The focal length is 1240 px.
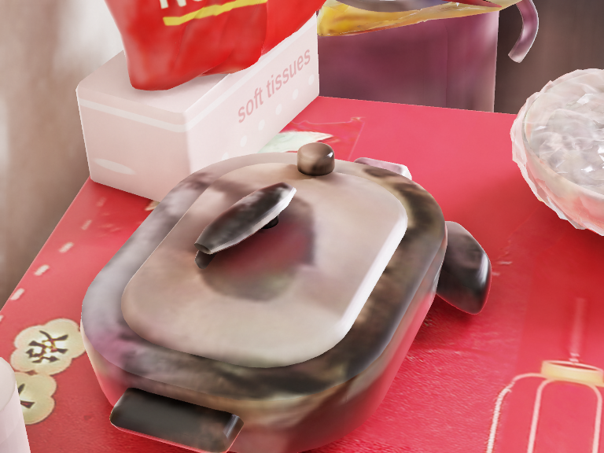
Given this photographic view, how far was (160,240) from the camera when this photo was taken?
2.836 feet

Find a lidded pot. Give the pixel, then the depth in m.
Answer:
(436, 246), 0.849 m

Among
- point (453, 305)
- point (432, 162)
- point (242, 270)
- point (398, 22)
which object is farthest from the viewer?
point (398, 22)

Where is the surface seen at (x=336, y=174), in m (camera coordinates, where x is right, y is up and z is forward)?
(0.025, 0.038, 0.907)

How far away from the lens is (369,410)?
781 mm

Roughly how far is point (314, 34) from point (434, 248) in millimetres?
336

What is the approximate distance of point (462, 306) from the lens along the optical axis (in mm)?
867

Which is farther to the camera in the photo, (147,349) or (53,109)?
(53,109)

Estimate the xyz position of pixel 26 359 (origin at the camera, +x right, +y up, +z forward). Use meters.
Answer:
(-0.192, -0.092, 0.866)

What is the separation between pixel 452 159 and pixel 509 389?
11.25 inches

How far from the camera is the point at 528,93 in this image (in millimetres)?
1542

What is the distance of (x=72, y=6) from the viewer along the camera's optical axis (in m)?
1.077

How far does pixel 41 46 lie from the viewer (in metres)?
1.021

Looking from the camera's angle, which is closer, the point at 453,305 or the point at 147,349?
the point at 147,349

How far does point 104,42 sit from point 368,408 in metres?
0.525

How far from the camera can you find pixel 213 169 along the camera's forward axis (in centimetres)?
93.6

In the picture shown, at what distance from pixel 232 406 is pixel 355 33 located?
0.585m

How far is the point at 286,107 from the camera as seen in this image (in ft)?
3.614
